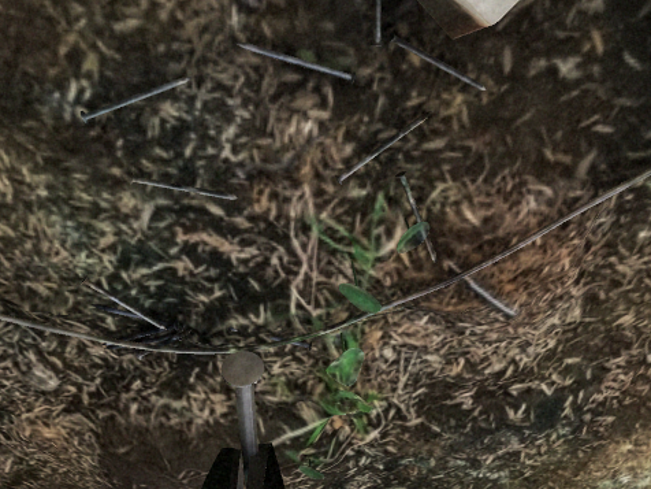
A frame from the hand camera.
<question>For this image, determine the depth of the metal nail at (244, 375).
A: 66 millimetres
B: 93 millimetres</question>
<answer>B</answer>
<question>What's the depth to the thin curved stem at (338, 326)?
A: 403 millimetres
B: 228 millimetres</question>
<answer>B</answer>
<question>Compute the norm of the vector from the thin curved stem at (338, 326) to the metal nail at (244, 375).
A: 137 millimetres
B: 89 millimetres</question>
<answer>A</answer>
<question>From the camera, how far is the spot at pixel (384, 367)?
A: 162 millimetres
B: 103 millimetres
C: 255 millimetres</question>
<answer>C</answer>
